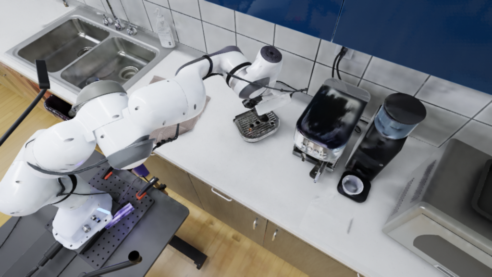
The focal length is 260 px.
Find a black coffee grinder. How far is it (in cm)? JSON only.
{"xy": [376, 152], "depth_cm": 88.9}
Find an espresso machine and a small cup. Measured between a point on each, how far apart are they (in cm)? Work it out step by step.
Espresso machine: at (320, 137), depth ≈ 78.4 cm
Small cup: at (355, 186), depth ≈ 100.0 cm
Gap in the image plane ≈ 27.2 cm
Depth gap = 100.0 - 78.4 = 21.6 cm
Total distance = sqrt(gap in the image plane^2 + depth gap^2) = sqrt(27.2^2 + 21.6^2) = 34.7 cm
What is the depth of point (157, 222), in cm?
103.0
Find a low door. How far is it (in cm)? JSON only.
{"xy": [224, 211], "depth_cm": 145.0}
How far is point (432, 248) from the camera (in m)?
0.773
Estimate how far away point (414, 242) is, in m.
0.807
